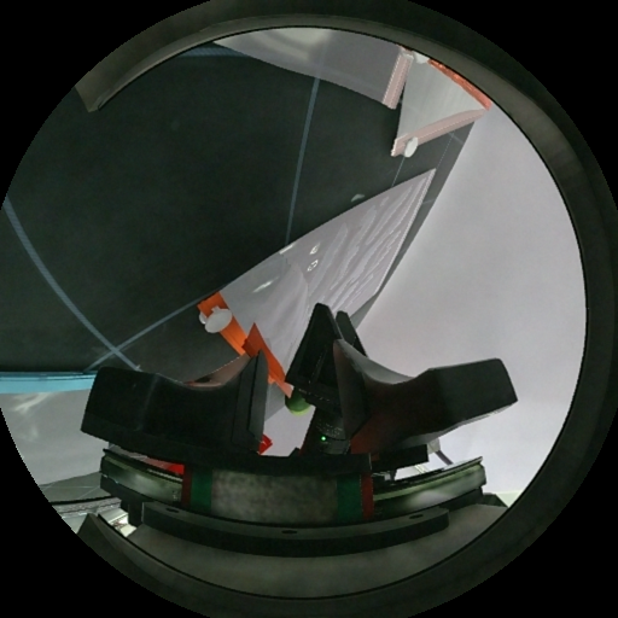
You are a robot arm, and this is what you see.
Is the clear bag @ (340, 250) more in the foreground than the spot at (221, 254)? (yes/no)
No.

Roughly how much farther back than the spot at (214, 301) is the spot at (234, 337) in centimeters?
The spot at (234, 337) is 4 centimetres farther back.

How far is the spot at (425, 156) from me, looking through this camera in centimeters?
The spot at (425, 156) sits about 16 centimetres away.

the camera and the spot at (174, 275) less than 4 centimetres apart? (yes/no)
No.

Could you estimate how far the spot at (292, 164) is from the camera in centimeters?
About 8 centimetres.

Is distance camera to the spot at (336, 433) smaller than 39 centimetres? (yes/no)
Yes.

how far away is the spot at (234, 337) from the clear bag @ (340, 250)
(in centimeters)
It comes to 10 centimetres.

Kindly provide the distance between the spot at (214, 301) and the spot at (292, 164). (in centimeters)
Estimated: 8 centimetres.

